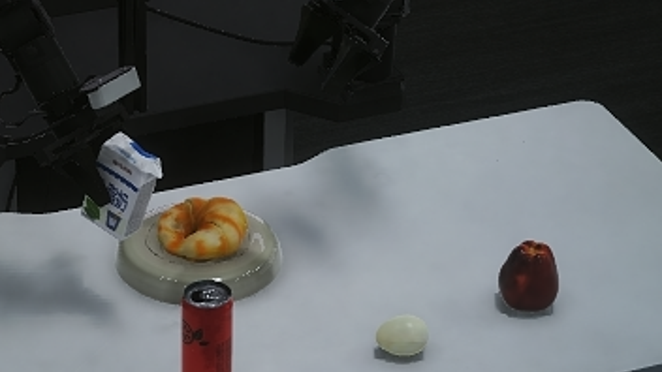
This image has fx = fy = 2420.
[request] Quick check: how far is the red soda can at 202,329 from the pale egg at 407,331? I need it in centimetres. Round it.
[reply] Roughly 27 centimetres
[request] What's the range from the camera to the red soda can at 202,329? I need it in centimetres. Round it.
[reply] Roughly 266 centimetres
[request] Along the viewing direction, how far away is pixel 598,284? I need it in centimetres. Round it.
[reply] Roughly 298 centimetres
[request] What's the depth of the dark red apple at 527,275 in this frame? I need it in centimetres. Round it.
[reply] Roughly 289 centimetres
[request] Who is nearer to the camera, pixel 360,91 or the pale egg at 407,331?
[reply] The pale egg at 407,331
